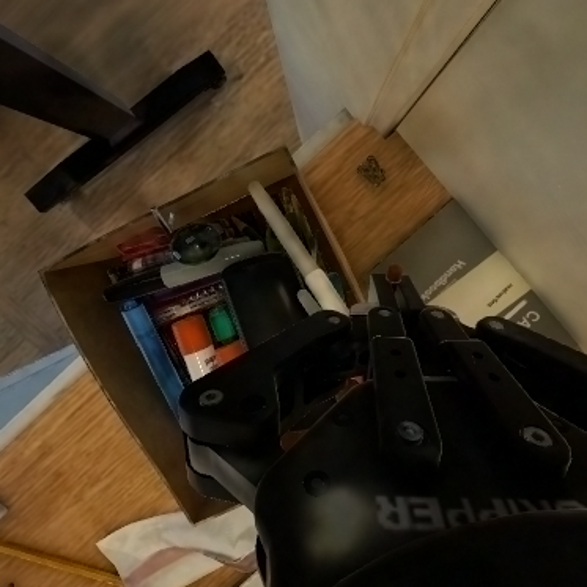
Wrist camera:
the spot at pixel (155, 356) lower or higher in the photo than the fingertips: Lower
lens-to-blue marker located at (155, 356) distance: 28.7 cm
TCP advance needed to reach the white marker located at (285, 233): 11.6 cm
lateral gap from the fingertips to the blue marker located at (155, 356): Left by 17.2 cm
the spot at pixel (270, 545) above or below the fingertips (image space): Below
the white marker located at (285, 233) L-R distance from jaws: Left by 6.3 cm
